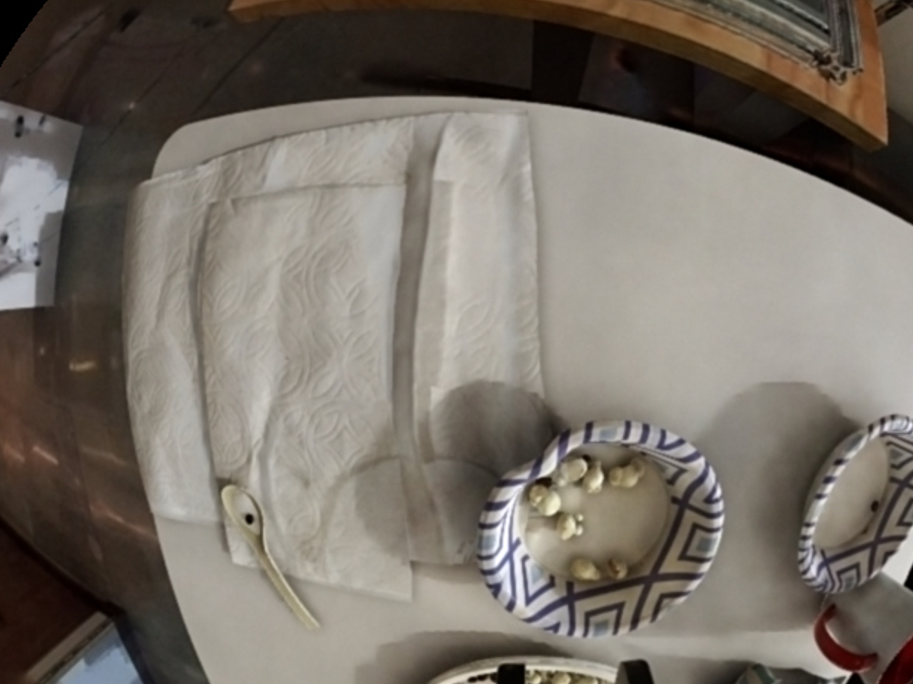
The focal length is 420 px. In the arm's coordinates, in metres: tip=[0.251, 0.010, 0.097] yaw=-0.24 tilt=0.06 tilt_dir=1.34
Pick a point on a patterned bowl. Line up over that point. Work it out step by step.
Patterned bowl: pixel (680, 539)
Going straight down, the gripper lands at: (543, 474)
Error right in the picture ≈ 0.092 m
Error up in the picture ≈ -0.047 m
Picture right, in the arm's axes = (cos(yaw), sin(yaw)) = (cos(-0.24), sin(-0.24)) = (0.971, -0.238)
Picture up, in the arm's axes = (-sin(yaw), cos(yaw)) = (0.238, 0.971)
Move = error right × picture right + error up × picture up = 0.092 × (0.971, -0.238) + (-0.047) × (0.238, 0.971) = (0.078, -0.068) m
Goal = tip + move = (0.251, 0.010) + (0.078, -0.068) = (0.329, -0.058) m
Distance to move = √(0.078² + (-0.068)²) = 0.103 m
Lined up before the move (within 0.02 m)? 0.103 ≥ 0.02, so no
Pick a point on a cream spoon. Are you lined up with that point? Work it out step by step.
Cream spoon: pixel (283, 586)
Going straight down, the gripper lands at: (543, 474)
Error right in the picture ≈ -0.199 m
Error up in the picture ≈ -0.103 m
Picture right, in the arm's axes = (cos(yaw), sin(yaw)) = (cos(-0.24), sin(-0.24)) = (0.971, -0.238)
Picture up, in the arm's axes = (-sin(yaw), cos(yaw)) = (0.238, 0.971)
Move = error right × picture right + error up × picture up = -0.199 × (0.971, -0.238) + (-0.103) × (0.238, 0.971) = (-0.218, -0.053) m
Goal = tip + move = (0.251, 0.010) + (-0.218, -0.053) = (0.033, -0.043) m
Distance to move = √((-0.218)² + (-0.053)²) = 0.224 m
Lined up (within 0.02 m)? 0.224 ≥ 0.02, so no
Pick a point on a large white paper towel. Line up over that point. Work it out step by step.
Large white paper towel: pixel (470, 275)
Going straight down, the gripper lands at: (543, 474)
Error right in the picture ≈ -0.041 m
Error up in the picture ≈ 0.119 m
Picture right, in the arm's axes = (cos(yaw), sin(yaw)) = (cos(-0.24), sin(-0.24)) = (0.971, -0.238)
Picture up, in the arm's axes = (-sin(yaw), cos(yaw)) = (0.238, 0.971)
Move = error right × picture right + error up × picture up = -0.041 × (0.971, -0.238) + 0.119 × (0.238, 0.971) = (-0.011, 0.125) m
Goal = tip + move = (0.251, 0.010) + (-0.011, 0.125) = (0.240, 0.135) m
Distance to move = √((-0.011)² + 0.125²) = 0.125 m
Lined up before the move (within 0.02 m)? 0.125 ≥ 0.02, so no
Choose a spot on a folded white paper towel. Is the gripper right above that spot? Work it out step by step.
Folded white paper towel: pixel (286, 290)
Going straight down, the gripper lands at: (543, 474)
Error right in the picture ≈ -0.162 m
Error up in the picture ≈ 0.116 m
Picture right, in the arm's axes = (cos(yaw), sin(yaw)) = (cos(-0.24), sin(-0.24)) = (0.971, -0.238)
Picture up, in the arm's axes = (-sin(yaw), cos(yaw)) = (0.238, 0.971)
Move = error right × picture right + error up × picture up = -0.162 × (0.971, -0.238) + 0.116 × (0.238, 0.971) = (-0.130, 0.151) m
Goal = tip + move = (0.251, 0.010) + (-0.130, 0.151) = (0.121, 0.161) m
Distance to move = √((-0.130)² + 0.151²) = 0.199 m
Lined up (within 0.02 m)? 0.199 ≥ 0.02, so no
